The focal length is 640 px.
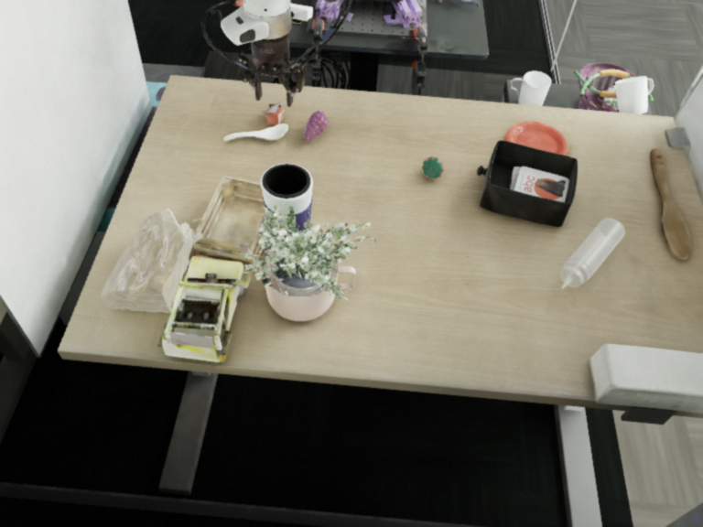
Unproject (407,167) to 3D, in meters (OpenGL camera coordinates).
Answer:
(0.118, 0.200, -1.349)

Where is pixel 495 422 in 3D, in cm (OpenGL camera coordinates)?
(40.6, -44.8, -181.5)

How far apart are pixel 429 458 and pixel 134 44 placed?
4.177ft

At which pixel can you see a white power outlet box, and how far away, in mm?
[680,381], 1004 mm

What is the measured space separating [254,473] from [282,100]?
3.155 ft

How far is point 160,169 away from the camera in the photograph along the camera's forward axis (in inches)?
51.87

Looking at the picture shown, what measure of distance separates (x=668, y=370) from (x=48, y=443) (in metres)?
1.527

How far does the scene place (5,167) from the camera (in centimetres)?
99.5

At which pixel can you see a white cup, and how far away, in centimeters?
(626,95), 156.4 centimeters

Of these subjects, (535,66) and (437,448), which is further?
(535,66)

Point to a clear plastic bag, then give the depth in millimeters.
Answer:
(164, 246), 1079 millimeters

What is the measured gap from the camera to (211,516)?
1.631 m

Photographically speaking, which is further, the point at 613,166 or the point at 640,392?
the point at 613,166

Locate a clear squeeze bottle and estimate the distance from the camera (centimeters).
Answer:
(589,246), 117.2 centimeters

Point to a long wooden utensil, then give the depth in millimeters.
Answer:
(681, 246), 1235 millimeters

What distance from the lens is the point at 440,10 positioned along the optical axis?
172.4 cm

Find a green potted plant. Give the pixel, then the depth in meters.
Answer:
[298, 270], 1.022 meters

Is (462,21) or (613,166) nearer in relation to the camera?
(613,166)

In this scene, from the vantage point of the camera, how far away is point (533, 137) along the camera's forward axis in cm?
141.6

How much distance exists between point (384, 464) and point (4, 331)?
3.541ft

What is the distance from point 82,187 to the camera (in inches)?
50.07

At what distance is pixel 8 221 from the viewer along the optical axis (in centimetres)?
102.1

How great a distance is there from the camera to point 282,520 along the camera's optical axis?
1610 mm
